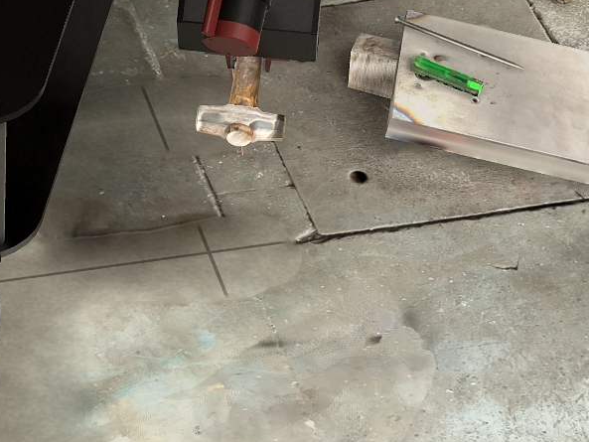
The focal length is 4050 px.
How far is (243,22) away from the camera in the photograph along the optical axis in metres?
3.837

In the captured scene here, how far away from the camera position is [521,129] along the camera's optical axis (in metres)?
4.384

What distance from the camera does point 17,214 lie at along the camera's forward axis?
408.8 cm

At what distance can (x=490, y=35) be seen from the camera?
4.499 meters

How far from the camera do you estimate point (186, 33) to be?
13.242 feet

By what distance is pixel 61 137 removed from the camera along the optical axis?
13.736 feet

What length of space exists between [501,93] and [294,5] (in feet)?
1.565

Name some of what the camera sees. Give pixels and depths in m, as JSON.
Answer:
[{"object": "grey metal slab", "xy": [548, 114], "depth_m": 4.413}, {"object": "green lighter", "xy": [424, 66], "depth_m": 4.415}, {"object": "hammer", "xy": [261, 124], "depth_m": 4.064}]

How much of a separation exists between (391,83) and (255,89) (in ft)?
1.339

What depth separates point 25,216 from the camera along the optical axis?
408.7 centimetres

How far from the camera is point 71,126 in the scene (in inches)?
165.42

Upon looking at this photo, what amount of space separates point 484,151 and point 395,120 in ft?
0.334

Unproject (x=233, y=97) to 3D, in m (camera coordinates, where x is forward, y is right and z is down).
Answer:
(4.097, -0.061, -0.125)

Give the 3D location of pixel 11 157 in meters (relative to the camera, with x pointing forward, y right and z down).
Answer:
(4.157, -0.290, -0.065)
